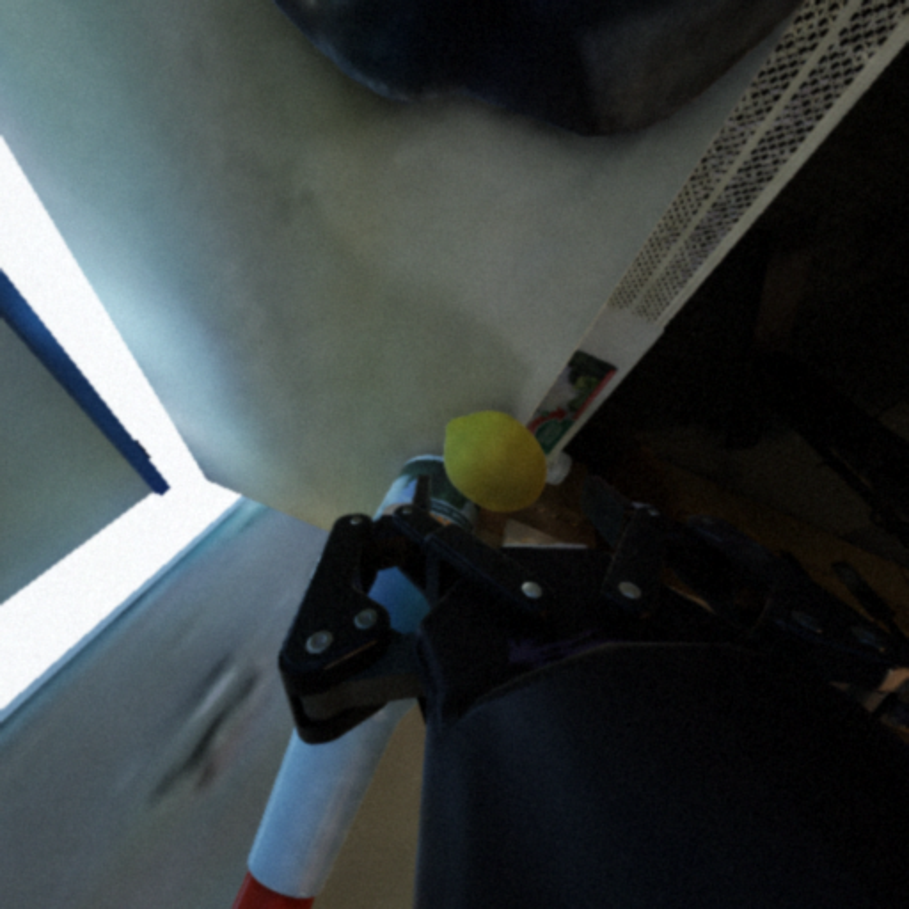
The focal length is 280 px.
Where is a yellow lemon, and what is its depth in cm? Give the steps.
Pixel: (513, 480)
Edge pixels: (443, 460), (545, 460)
Apparent span = 545 - 443 = 102 px
Actual span ≈ 6.5 cm
Distance from the camera = focal length · actual span / apparent span = 280 · 6.5 / 102 = 17.8 cm
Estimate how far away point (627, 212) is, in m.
0.12
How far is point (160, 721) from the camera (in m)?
0.28
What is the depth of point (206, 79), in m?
0.13
